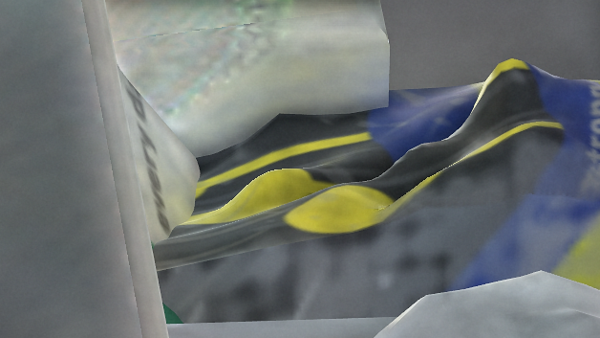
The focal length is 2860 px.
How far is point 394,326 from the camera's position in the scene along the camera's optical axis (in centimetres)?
33.6

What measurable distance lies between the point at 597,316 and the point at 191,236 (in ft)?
0.67

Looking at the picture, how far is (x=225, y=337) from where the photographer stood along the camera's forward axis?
381mm

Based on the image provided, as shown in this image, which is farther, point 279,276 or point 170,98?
point 170,98

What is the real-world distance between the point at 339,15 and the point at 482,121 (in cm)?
4.8

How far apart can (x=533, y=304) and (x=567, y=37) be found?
344mm

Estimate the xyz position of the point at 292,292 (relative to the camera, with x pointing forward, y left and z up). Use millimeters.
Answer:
(525, 1, -23)

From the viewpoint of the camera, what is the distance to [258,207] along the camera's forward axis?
0.55 m

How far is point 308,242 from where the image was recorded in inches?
20.54

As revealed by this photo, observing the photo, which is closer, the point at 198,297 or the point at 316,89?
the point at 198,297

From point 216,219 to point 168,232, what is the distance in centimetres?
1.1

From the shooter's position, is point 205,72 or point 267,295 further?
point 205,72

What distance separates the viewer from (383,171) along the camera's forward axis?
56.5 cm

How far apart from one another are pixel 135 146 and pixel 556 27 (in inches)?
6.31

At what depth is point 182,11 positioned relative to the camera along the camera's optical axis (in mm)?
579

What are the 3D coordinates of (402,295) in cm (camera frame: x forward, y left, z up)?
(53.1, -1.9, -2.3)

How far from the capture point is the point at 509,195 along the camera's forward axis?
52.6 centimetres

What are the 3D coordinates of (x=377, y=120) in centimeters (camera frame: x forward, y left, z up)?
(58.7, -1.6, 1.0)

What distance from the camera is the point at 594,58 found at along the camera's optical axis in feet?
2.20

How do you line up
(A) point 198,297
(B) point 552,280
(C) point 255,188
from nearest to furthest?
(B) point 552,280 → (A) point 198,297 → (C) point 255,188

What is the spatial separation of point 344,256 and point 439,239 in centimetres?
1.8

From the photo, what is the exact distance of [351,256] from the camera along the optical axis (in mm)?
526

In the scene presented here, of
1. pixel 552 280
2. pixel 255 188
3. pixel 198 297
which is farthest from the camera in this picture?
pixel 255 188
